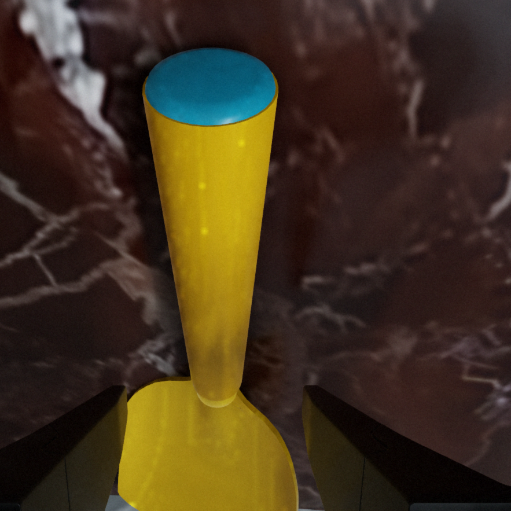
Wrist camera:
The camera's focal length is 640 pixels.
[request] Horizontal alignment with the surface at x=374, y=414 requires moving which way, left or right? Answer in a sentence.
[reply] Relative to my fingers, the surface at x=374, y=414 is on my right.
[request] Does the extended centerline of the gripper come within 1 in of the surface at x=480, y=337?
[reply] Nope.
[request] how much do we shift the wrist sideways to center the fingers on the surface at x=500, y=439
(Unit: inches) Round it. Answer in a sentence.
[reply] Taken left-right from the claw, the surface at x=500, y=439 is located 4 in to the right.
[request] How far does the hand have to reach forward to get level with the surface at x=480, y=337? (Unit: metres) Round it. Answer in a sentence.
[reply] In the pointing direction, the distance still to close between the jaws and the surface at x=480, y=337 is 0.02 m.
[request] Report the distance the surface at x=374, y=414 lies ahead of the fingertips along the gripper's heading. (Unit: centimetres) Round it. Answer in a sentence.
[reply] Looking down the gripper's axis, the fingertips are behind the surface at x=374, y=414 by 4 cm.
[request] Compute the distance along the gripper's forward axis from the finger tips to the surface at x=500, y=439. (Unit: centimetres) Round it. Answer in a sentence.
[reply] Only counting the approach direction, the surface at x=500, y=439 is forward of the fingertip plane by 4 cm.
